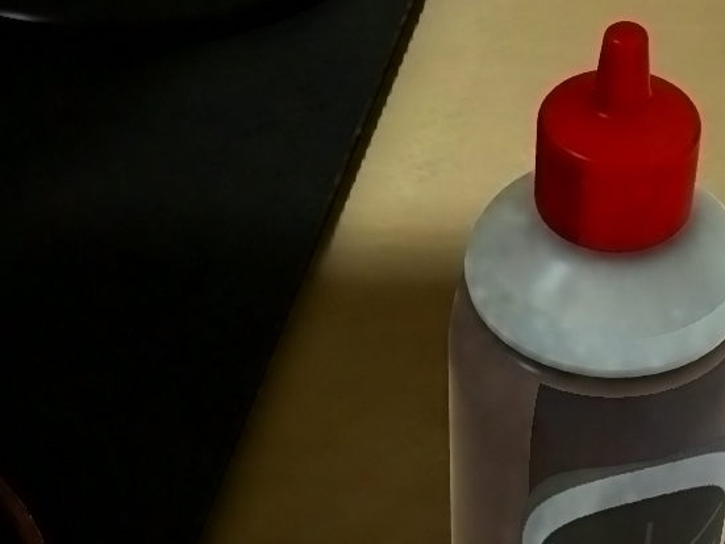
Along the viewing direction, how far away is the surface at x=84, y=82?
A: 39.9 cm
B: 67.6 cm
C: 193.7 cm
D: 114.4 cm
A
Guess how far the surface at x=305, y=287 is from the lens.
A: 9.4 cm
B: 18.1 cm
C: 67.6 cm
D: 35.0 cm
D
whats closer to the camera the surface at x=383, y=513 or the surface at x=504, y=406
A: the surface at x=504, y=406
B: the surface at x=383, y=513
A
Is the surface at x=666, y=302 farther from the camera than the surface at x=79, y=42?
A: Yes
B: No
B
What's the depth of the surface at x=83, y=5 in this frame?
A: 8.7 cm
B: 86.8 cm
C: 40.3 cm
D: 18.7 cm
C
need distance the surface at x=79, y=42 to the surface at x=83, y=5
In cm, please.
0.9 cm
